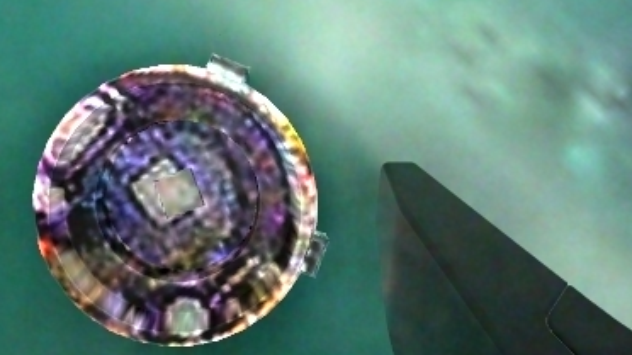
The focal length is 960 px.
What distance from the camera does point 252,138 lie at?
0.438ft

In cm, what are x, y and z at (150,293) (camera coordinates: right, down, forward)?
(-2.4, 1.6, 13.5)

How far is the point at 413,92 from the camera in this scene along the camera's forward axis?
140 millimetres

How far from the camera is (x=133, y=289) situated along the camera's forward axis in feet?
0.44

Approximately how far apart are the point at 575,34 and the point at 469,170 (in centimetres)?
2.5

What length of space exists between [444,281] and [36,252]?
0.07 m

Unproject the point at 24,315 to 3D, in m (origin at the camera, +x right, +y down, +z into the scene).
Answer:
(-0.043, 0.020, 0.139)

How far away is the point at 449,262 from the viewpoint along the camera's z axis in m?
0.10

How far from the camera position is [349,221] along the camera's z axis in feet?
0.46

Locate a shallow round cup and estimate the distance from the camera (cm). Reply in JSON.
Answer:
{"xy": [162, 296], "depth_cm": 13.5}

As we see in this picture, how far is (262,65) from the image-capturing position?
5.40 inches

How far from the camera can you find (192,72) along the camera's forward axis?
0.12m

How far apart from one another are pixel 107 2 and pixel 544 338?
80 mm

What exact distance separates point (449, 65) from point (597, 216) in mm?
31

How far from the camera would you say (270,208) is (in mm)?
135
